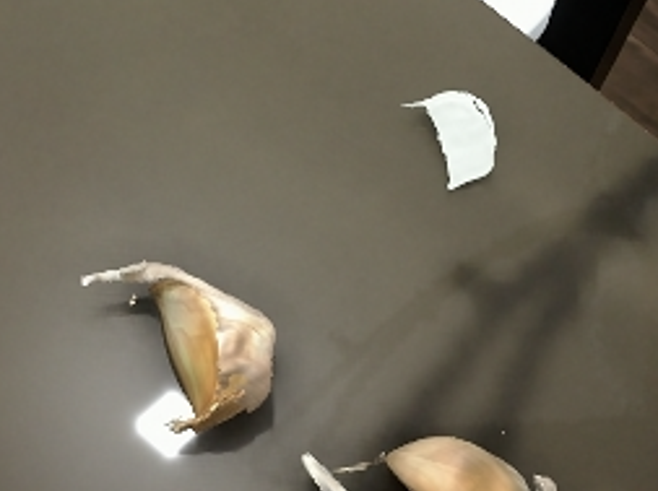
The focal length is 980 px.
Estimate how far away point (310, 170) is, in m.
0.230
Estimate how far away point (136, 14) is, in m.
0.254
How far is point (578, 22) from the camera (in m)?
0.969
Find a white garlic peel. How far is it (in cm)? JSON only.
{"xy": [466, 154], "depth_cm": 23.0}
